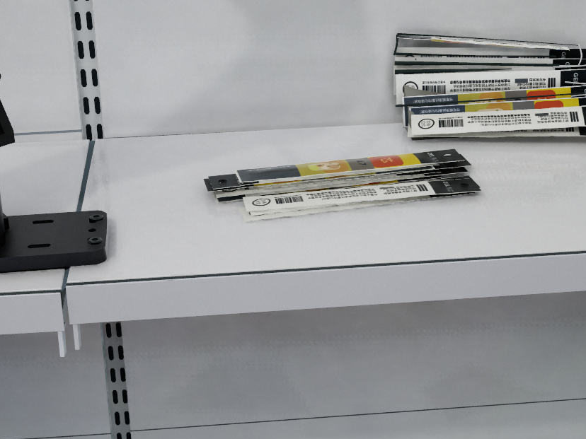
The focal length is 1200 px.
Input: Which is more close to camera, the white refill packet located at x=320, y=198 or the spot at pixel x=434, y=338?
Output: white refill packet located at x=320, y=198
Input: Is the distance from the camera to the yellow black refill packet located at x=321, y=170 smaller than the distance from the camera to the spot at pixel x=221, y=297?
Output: No.
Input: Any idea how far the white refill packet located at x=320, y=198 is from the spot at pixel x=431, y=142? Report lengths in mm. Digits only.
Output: 161
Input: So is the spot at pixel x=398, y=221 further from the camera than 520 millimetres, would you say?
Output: Yes.
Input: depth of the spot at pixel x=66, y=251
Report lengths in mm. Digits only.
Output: 810
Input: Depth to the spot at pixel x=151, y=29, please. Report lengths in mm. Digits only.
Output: 1009
